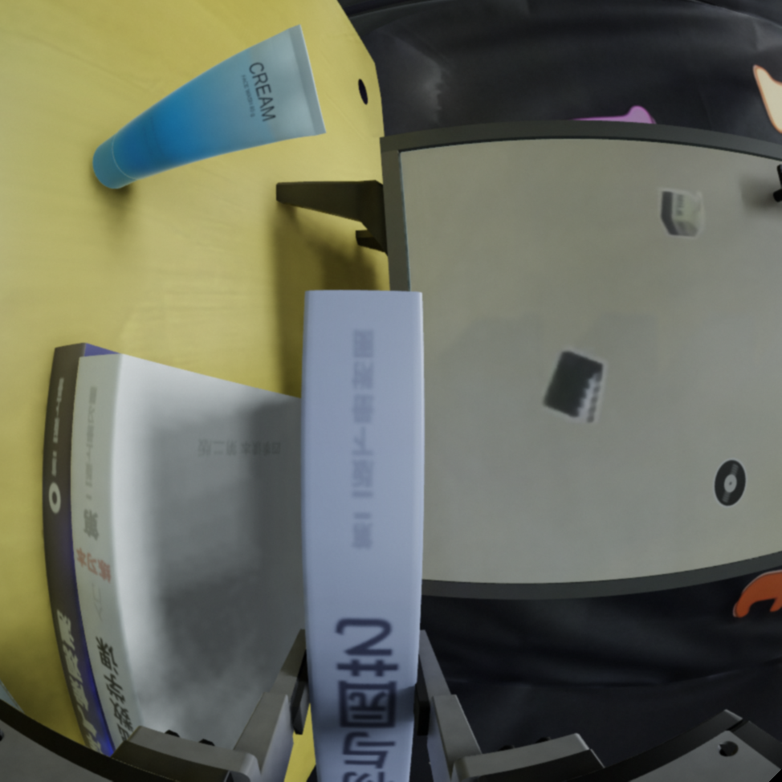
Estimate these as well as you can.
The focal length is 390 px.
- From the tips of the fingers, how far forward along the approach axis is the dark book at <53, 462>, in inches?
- About 0.2 inches, forward only.
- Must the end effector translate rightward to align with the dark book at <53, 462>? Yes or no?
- no
